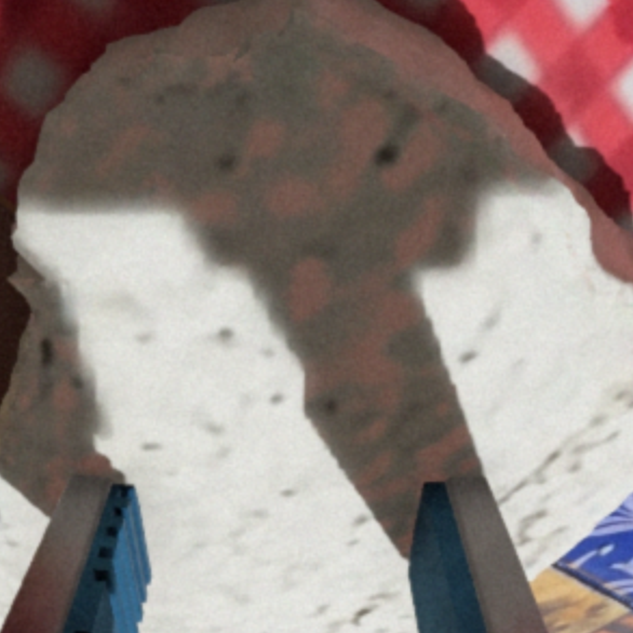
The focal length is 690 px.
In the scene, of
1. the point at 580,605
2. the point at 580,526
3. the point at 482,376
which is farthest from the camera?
the point at 580,605

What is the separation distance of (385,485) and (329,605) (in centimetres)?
3.6

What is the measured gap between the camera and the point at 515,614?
0.07 meters

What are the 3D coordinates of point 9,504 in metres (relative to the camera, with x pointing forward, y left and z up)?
(0.097, 0.047, -0.030)

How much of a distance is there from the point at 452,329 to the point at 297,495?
35 millimetres

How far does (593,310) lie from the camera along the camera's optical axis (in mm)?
77

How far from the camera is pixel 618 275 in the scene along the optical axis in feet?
0.25

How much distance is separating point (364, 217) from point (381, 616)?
0.08 meters

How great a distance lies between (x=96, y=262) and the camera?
0.07 metres

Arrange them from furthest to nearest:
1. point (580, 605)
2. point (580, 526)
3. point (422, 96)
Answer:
point (580, 605), point (580, 526), point (422, 96)

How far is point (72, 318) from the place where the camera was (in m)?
0.07

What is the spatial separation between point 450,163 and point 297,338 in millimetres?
26

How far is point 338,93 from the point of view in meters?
0.06

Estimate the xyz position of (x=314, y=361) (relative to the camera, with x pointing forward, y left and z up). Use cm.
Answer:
(8.0, 0.0, -0.5)

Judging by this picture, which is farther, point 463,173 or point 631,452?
point 631,452

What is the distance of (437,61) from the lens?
69 mm

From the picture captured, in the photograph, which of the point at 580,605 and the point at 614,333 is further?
the point at 580,605

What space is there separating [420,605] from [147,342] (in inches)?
2.13

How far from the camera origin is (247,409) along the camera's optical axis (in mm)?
84

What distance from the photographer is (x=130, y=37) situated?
0.266ft

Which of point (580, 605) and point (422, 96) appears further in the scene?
point (580, 605)

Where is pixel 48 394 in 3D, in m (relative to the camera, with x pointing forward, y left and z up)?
(0.083, 0.033, -0.010)

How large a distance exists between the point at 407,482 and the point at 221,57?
62 mm
